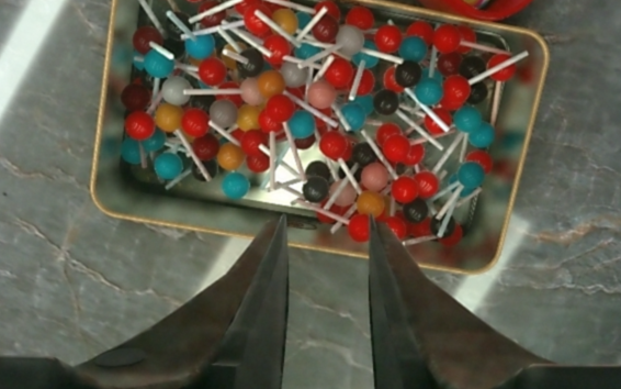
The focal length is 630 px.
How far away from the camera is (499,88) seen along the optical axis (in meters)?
0.319

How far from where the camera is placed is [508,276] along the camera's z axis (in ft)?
1.165

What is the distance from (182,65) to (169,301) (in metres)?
0.132

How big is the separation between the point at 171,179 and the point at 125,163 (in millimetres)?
25

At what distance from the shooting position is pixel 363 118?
12.07 inches

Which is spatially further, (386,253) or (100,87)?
(100,87)

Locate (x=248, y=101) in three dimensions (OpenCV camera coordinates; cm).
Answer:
(-3.0, -4.5, 30.7)

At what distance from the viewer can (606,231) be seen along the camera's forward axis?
1.151ft

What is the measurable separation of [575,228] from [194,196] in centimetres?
21.0

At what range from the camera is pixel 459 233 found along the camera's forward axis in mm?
332

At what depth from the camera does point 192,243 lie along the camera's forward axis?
345mm

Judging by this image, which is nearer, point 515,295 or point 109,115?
point 109,115

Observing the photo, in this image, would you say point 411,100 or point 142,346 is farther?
point 411,100

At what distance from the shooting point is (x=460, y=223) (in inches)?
13.46

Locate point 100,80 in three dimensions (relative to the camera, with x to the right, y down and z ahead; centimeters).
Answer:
(-10.7, -5.8, 32.3)

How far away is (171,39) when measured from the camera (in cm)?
30.5

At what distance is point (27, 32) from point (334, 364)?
240 millimetres
